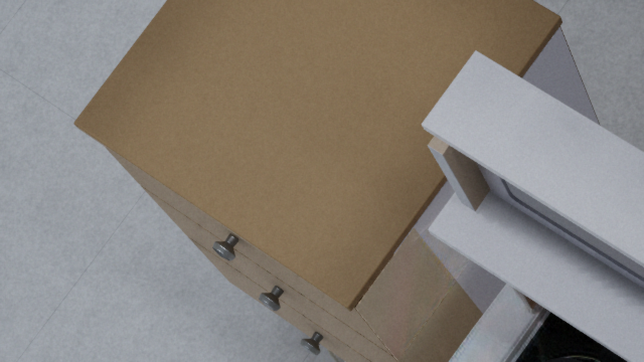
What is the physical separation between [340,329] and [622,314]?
0.53 meters

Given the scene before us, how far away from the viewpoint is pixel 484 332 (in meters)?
2.38

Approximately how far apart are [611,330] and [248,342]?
3.306 feet

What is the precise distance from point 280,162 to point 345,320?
189 millimetres

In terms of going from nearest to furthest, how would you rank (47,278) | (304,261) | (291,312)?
(304,261) < (291,312) < (47,278)

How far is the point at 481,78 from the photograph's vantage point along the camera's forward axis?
199.5cm

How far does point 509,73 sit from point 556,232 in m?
0.17

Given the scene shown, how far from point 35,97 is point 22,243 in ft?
0.65

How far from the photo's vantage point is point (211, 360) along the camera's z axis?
9.869 feet

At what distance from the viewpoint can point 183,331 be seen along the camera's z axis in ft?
9.94

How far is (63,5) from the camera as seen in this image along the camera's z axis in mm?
3228

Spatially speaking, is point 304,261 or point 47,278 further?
point 47,278

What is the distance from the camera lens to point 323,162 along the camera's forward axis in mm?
2328

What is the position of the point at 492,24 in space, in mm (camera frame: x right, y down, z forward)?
(159, -146, 2333)

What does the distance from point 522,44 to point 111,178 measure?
3.059 feet

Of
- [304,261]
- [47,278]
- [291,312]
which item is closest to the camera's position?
[304,261]

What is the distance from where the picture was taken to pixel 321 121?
234.3cm

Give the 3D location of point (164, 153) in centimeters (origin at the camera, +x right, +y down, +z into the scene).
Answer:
(-15.0, -2.6, 237.2)

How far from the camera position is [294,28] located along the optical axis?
2.38 meters

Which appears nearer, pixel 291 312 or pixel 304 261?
pixel 304 261

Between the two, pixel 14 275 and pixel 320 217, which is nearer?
pixel 320 217

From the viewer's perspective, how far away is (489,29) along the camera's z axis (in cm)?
233.2

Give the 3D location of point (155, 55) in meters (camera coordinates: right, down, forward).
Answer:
(-0.161, -0.121, 2.410)
